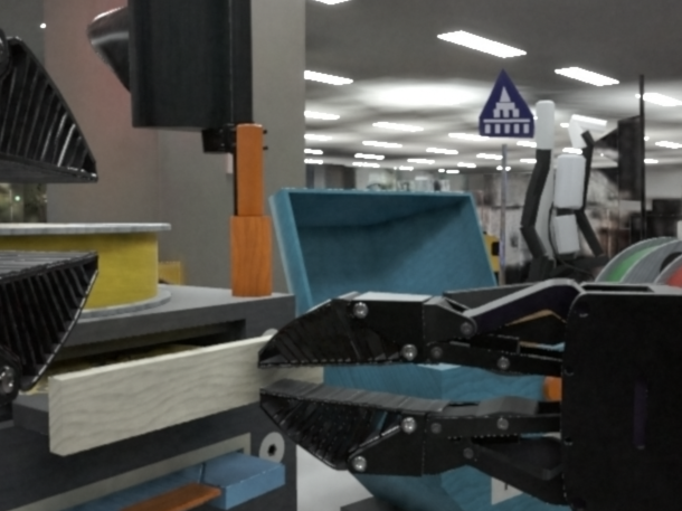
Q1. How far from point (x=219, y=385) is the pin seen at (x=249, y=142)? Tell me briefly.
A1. The vector from the pin seen at (x=249, y=142) to point (x=219, y=385) has a length of 15.4 cm.

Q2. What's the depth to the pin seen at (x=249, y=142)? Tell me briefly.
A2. The pin seen at (x=249, y=142) sits 41.7 cm from the camera.

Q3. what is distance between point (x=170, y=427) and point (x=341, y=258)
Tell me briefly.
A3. Point (x=170, y=427) and point (x=341, y=258) are 29.6 cm apart.

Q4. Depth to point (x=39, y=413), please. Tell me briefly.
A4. The distance from the camera to point (x=39, y=413) is 27.1 cm.

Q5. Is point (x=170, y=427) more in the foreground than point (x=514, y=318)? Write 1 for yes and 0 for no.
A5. 0

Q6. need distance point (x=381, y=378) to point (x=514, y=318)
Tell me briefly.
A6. In the real scene, point (x=381, y=378) and point (x=514, y=318) are separated by 17.9 cm, point to point.

